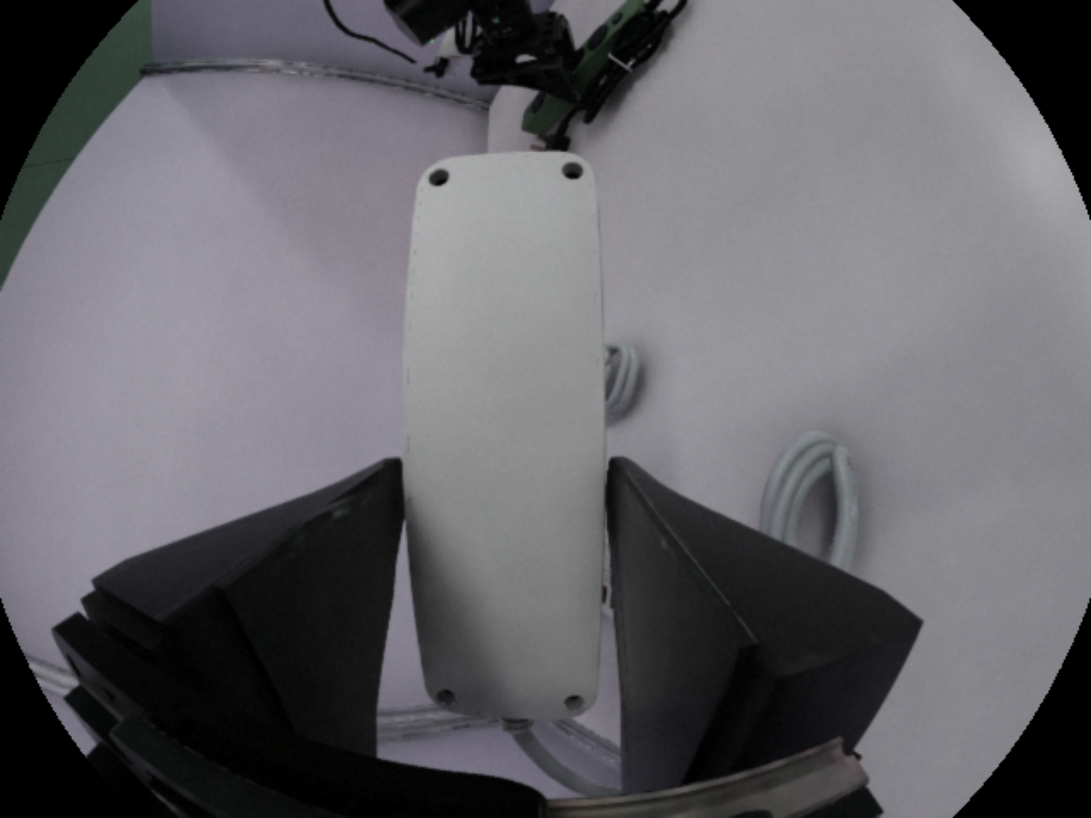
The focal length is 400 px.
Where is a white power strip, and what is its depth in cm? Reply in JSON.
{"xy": [488, 622], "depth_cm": 9.0}
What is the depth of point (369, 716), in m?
0.06
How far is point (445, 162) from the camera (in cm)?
9.2
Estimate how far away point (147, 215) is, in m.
0.35
